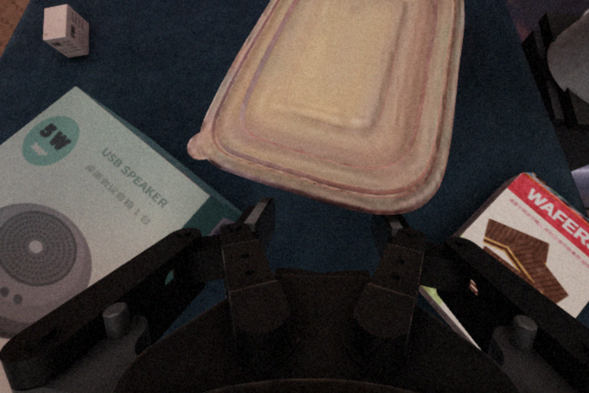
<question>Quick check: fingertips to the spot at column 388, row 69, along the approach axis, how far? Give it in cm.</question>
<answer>2.1</answer>
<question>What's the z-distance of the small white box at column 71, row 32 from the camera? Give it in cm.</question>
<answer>33.6</answer>
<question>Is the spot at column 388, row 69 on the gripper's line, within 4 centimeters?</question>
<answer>Nope</answer>
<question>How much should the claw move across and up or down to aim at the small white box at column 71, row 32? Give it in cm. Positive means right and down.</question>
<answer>(-32.7, -15.2)</answer>
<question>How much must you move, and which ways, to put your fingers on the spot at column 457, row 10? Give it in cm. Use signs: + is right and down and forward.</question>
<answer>(+8.8, -12.3, +5.4)</answer>
